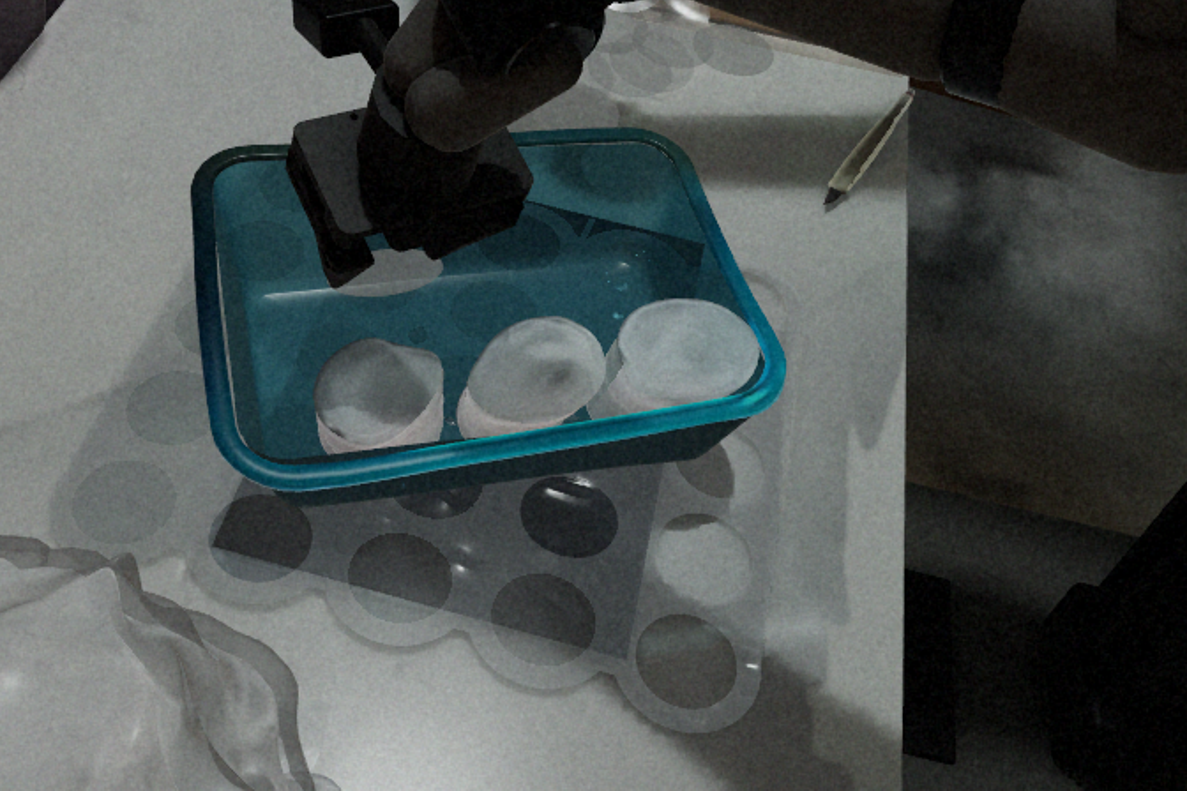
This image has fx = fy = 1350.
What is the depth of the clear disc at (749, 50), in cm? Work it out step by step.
Real size ≈ 4.5 cm
Opposite edges: (714, 50), (771, 50)
Size in the image = 771 - 714 = 57 px
Depth = focal length * real size / size in the image = 1350 * 4.5 / 57 = 106.6 cm
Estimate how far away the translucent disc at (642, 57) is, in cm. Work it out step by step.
Real size ≈ 6.1 cm
Opposite edges: (611, 47), (692, 74)
Size in the image = sqrt((692 - 611)^2 + (74 - 47)^2) = 85 px
Depth = focal length * real size / size in the image = 1350 * 6.1 / 85 = 96.9 cm
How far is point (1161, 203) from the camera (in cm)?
215.7
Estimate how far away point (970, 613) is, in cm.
135.2
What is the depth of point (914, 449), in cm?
173.8
